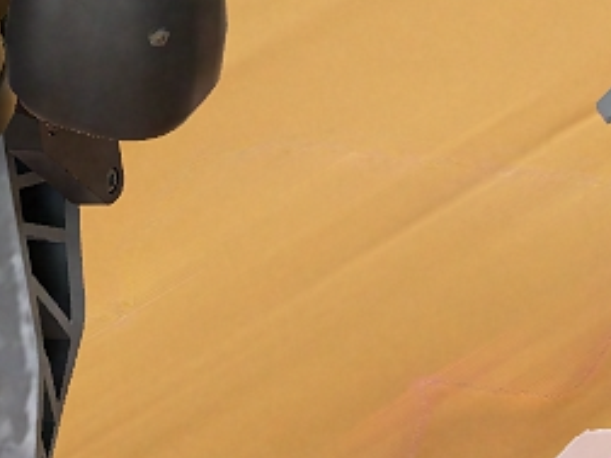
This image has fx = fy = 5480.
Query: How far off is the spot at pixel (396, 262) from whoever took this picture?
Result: Depth: 112 cm.
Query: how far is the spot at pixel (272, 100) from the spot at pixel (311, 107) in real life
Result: approx 1 cm
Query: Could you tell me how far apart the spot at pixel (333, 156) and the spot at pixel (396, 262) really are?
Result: Around 5 cm.
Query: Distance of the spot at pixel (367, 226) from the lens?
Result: Somewhere near 113 cm.
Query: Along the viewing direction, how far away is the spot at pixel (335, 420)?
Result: 107 cm or so.
